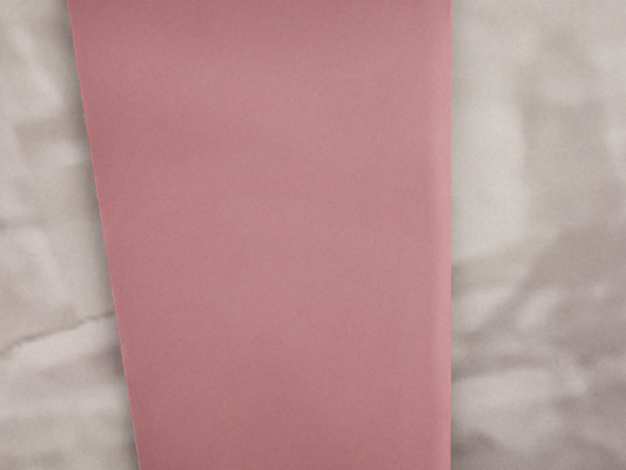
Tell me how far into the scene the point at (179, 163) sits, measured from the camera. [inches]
6.4 in
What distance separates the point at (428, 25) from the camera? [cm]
15.6 cm
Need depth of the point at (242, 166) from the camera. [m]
0.164 m
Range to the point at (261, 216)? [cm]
16.8 cm
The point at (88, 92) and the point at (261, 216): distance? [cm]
4.0 cm
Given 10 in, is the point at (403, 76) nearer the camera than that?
yes
